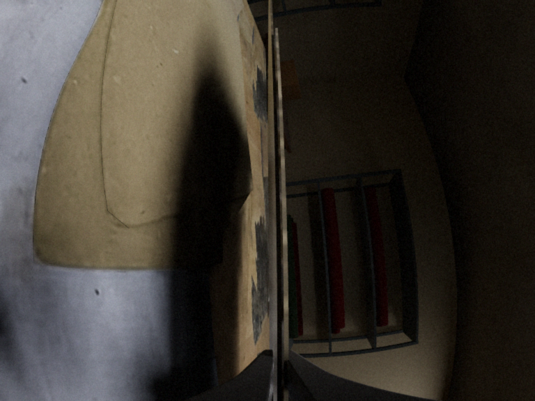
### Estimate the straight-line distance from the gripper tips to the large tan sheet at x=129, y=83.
0.161 m, roughly.

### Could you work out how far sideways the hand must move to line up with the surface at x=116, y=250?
Estimate: 0.083 m to the left.

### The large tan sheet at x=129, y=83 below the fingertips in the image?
No.

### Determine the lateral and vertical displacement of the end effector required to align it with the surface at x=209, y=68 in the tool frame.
0.068 m to the left and 0.214 m up to line up with the surface at x=209, y=68.

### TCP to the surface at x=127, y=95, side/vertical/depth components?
Move the gripper 0.087 m to the left, 0.123 m up and 0.034 m forward.

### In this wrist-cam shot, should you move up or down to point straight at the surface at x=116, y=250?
Up in the wrist-cam view.

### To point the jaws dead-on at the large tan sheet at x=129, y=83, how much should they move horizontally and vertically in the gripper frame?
The in-plane displacement from the gripper axis to the large tan sheet at x=129, y=83 amounts to 0.087 m to the left and 0.131 m up.

